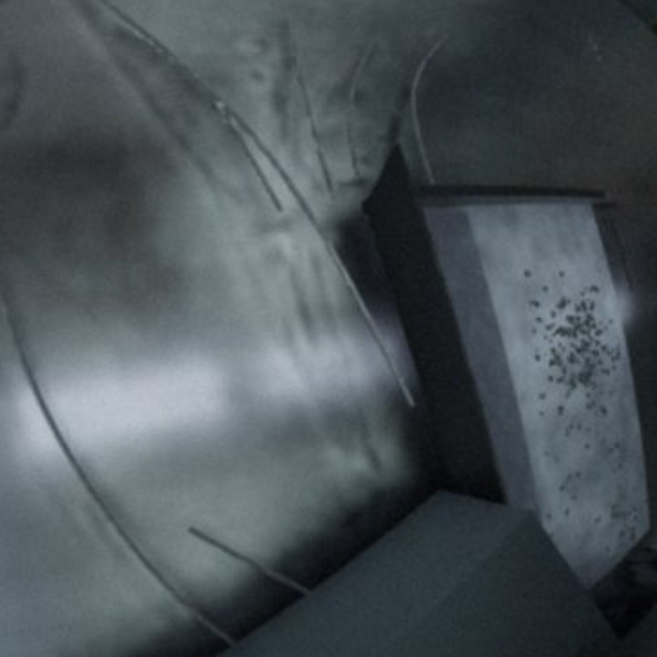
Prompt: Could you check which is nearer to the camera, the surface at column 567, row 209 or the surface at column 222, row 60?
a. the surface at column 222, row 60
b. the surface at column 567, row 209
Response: a. the surface at column 222, row 60

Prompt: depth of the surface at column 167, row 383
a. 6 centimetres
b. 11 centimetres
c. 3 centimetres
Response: a. 6 centimetres

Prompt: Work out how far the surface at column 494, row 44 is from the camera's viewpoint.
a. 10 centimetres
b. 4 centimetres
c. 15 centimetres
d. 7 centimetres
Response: a. 10 centimetres

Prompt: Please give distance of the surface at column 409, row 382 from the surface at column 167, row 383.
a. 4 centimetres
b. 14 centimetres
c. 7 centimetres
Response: a. 4 centimetres

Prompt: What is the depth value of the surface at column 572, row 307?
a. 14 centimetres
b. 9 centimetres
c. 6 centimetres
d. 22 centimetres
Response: b. 9 centimetres

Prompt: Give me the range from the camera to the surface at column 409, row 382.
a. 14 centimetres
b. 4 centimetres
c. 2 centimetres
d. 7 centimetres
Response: d. 7 centimetres

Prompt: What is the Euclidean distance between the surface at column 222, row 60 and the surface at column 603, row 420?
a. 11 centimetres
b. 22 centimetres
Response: a. 11 centimetres

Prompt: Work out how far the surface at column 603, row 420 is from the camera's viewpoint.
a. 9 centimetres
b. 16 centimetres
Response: a. 9 centimetres

